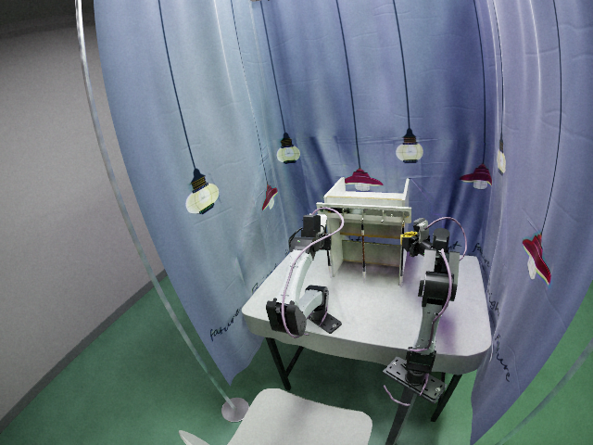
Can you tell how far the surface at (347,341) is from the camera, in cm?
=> 94.3 cm
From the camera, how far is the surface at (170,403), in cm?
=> 142.2 cm
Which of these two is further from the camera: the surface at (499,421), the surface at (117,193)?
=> the surface at (499,421)
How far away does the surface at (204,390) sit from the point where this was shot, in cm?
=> 152.1 cm
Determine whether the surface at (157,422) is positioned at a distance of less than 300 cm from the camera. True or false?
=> true
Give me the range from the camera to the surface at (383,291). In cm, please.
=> 113.1 cm
